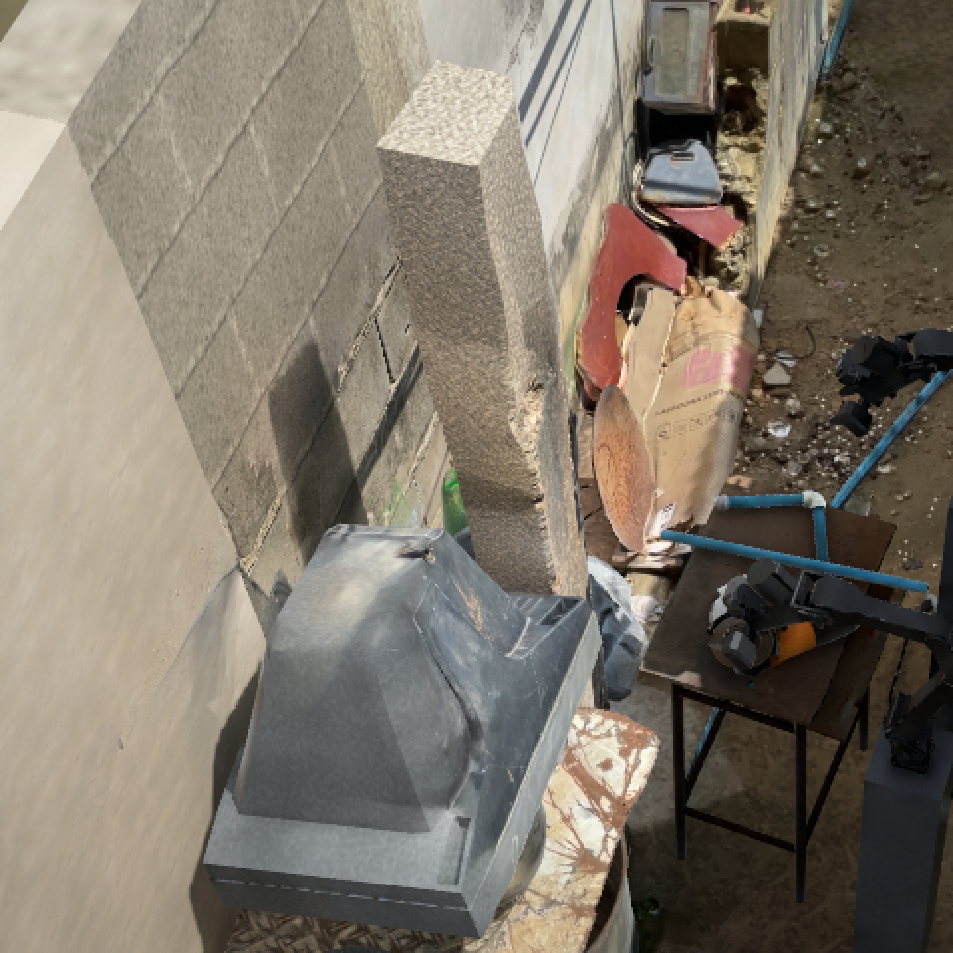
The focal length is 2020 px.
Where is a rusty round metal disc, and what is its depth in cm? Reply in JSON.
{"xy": [632, 471], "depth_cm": 475.8}
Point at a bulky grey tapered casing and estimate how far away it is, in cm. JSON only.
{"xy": [415, 683], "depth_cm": 299.7}
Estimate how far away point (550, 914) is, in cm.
333.6
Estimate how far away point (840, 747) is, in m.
4.286
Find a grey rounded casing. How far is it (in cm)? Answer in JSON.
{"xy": [680, 171], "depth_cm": 529.9}
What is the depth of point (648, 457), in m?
4.806
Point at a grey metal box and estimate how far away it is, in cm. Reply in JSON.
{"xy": [668, 90], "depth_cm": 522.3}
